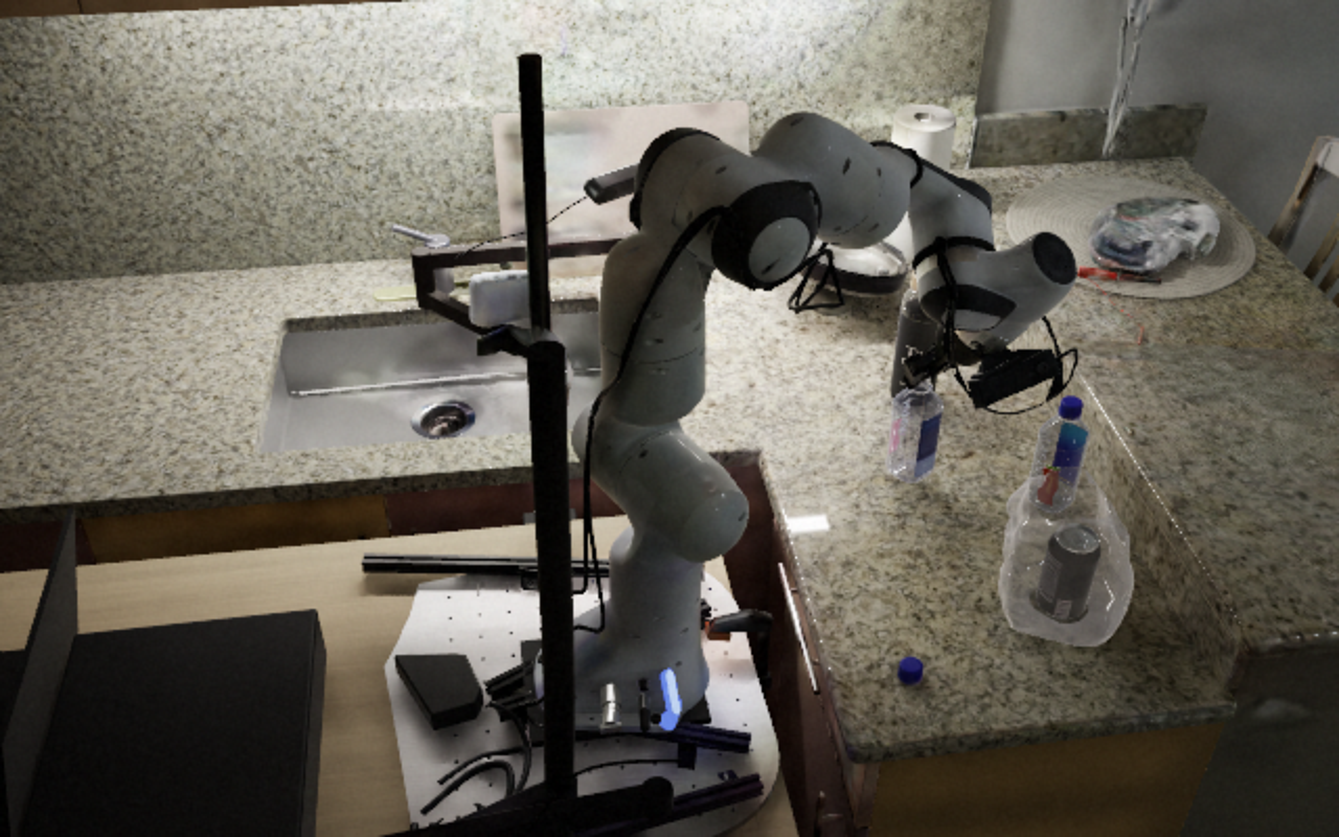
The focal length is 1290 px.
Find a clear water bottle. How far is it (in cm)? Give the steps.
Pixel: (917, 453)
Endpoints: (889, 425), (938, 433)
Span in pixels = sqrt((938 - 889)^2 + (433 - 425)^2) = 50 px
True span ≈ 7.1 cm
Distance = focal length * true span / span in pixels = 1290 * 7.1 / 50 = 183.2 cm
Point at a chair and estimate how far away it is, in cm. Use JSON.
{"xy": [1312, 176], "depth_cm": 241.1}
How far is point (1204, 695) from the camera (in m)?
1.603
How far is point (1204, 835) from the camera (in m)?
1.811
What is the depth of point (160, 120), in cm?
221.4
